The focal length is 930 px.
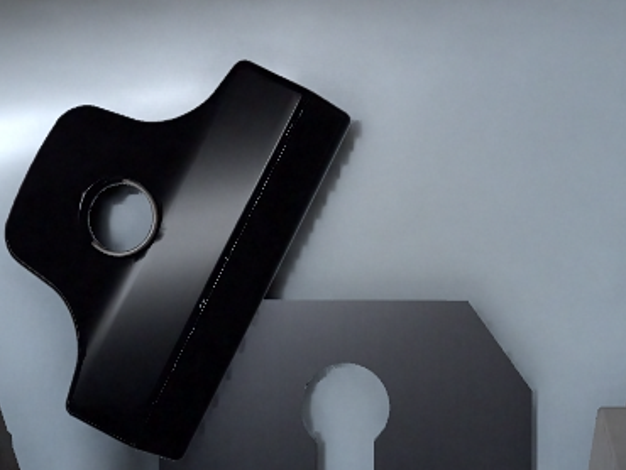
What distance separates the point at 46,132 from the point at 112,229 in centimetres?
1.4

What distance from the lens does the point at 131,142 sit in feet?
0.359

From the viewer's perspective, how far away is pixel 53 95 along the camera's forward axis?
0.116 m

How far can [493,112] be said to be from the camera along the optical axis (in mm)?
110

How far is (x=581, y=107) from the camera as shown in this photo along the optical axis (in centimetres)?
10.9

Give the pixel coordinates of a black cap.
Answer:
(183, 286)

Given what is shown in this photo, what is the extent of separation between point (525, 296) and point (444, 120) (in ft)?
0.075

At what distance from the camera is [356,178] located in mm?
111

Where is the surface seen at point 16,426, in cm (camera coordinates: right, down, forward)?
(-3.5, 2.3, 11.4)

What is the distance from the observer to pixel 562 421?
10.7 cm

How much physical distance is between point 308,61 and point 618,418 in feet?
0.185

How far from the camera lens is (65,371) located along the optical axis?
0.114 metres

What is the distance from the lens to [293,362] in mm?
109

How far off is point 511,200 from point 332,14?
0.101ft

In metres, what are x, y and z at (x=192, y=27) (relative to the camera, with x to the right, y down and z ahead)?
(-0.014, -0.024, 0.114)
